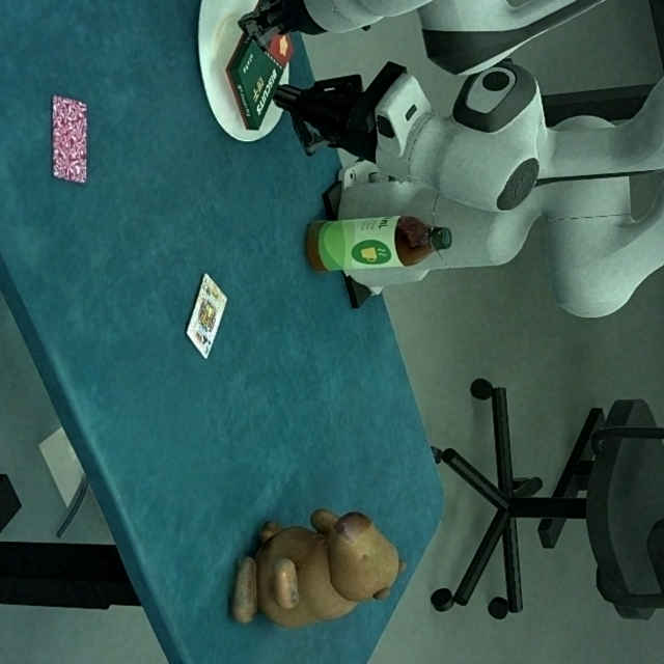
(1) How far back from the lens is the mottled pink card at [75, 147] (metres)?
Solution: 1.77
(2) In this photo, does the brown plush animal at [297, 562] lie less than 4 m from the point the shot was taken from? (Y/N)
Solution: Y
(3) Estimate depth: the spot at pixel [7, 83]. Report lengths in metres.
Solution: 1.68
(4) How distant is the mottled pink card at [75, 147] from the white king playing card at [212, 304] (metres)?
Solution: 0.30
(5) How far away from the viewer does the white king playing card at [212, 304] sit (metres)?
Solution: 1.99
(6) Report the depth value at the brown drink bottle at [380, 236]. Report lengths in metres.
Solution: 2.15
